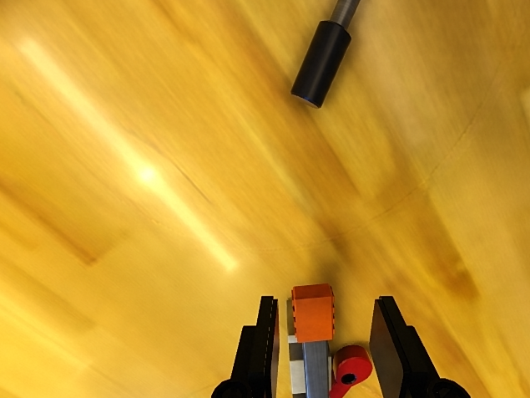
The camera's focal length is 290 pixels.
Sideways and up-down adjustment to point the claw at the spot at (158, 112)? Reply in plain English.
Approximately 9.0 centimetres left and 8.6 centimetres up.
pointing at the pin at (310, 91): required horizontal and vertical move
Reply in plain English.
The offset is 0.7 centimetres left and 9.7 centimetres up.
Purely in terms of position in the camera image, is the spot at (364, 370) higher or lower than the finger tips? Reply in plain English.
The spot at (364, 370) is lower in the camera image.
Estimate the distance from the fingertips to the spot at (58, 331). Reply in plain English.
Estimated at 20.9 centimetres.
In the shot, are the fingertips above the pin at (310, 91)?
No.
